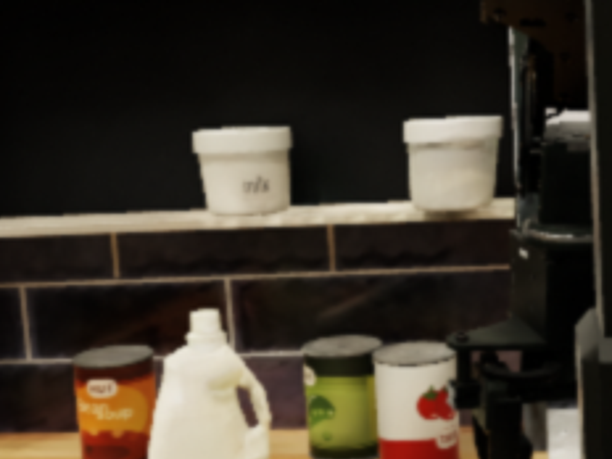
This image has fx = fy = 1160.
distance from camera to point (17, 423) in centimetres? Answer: 72.4 cm
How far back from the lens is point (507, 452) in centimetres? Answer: 45.1 cm
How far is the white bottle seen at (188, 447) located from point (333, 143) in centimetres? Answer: 19.8 cm
